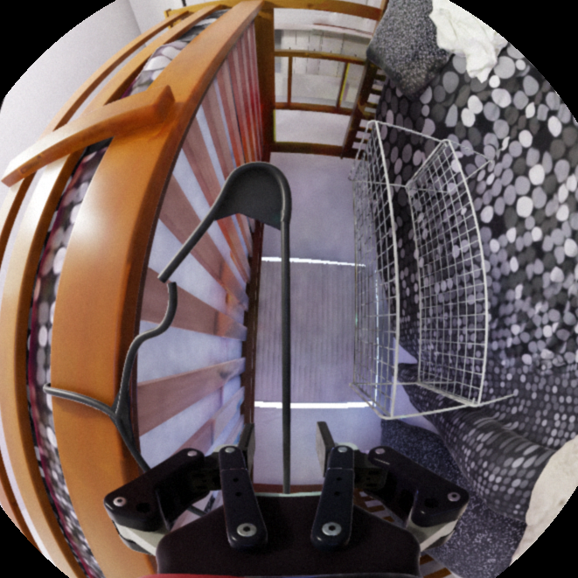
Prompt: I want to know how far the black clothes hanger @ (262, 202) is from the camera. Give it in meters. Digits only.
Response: 0.143

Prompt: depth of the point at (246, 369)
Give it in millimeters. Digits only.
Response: 1056

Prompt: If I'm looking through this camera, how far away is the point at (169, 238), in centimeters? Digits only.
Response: 33.0

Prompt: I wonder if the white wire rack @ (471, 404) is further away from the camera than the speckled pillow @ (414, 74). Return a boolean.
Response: false

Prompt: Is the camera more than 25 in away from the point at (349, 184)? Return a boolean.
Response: true

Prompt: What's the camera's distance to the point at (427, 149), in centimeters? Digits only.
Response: 66.0

